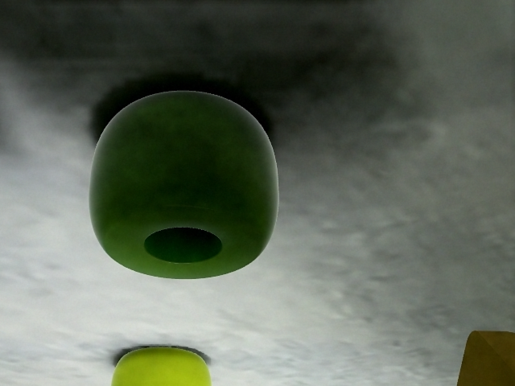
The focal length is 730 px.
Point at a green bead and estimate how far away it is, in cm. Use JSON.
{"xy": [216, 177], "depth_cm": 9.7}
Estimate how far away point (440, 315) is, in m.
0.182
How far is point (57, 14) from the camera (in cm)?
9.4
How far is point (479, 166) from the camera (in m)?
0.124
